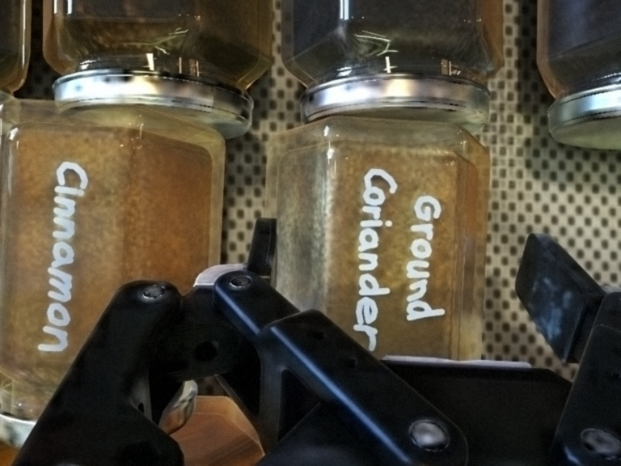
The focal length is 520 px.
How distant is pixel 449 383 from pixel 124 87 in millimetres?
114

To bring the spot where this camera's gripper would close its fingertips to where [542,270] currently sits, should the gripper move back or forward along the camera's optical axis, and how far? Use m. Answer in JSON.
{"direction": "back", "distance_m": 0.023}

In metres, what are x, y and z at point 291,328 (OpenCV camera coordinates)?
(-0.003, 0.018, 0.095)

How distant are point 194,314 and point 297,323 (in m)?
0.030

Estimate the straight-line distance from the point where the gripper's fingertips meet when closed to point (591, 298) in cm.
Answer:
6.3

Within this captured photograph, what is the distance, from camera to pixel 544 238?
0.510ft

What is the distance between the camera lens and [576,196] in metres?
0.215

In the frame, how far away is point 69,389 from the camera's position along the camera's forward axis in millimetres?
84

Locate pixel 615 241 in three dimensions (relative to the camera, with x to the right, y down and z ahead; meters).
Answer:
(0.127, 0.004, 0.215)

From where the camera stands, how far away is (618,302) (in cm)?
11.9

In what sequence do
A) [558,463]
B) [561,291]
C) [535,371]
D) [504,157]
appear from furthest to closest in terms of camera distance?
[504,157] > [561,291] > [535,371] > [558,463]

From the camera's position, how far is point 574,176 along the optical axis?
21.5 cm

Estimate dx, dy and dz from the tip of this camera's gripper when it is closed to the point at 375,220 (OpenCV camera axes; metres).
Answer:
(-0.011, -0.006, -0.030)

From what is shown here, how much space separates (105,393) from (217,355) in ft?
0.119

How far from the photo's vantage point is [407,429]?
75mm

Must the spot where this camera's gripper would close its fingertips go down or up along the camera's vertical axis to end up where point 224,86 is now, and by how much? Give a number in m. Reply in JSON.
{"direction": "up", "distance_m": 0.046}

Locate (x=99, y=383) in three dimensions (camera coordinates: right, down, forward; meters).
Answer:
(-0.035, 0.025, 0.086)

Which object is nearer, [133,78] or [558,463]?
[558,463]

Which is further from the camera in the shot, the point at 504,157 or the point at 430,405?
the point at 504,157

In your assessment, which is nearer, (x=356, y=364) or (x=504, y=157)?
(x=356, y=364)

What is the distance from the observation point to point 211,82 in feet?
0.501

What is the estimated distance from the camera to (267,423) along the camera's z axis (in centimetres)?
10.5

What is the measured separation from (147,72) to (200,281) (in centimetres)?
6.2

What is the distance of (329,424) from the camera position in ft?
0.275

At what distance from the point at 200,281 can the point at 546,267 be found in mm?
97

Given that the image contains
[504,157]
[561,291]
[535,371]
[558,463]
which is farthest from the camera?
[504,157]

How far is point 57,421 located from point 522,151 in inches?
7.70
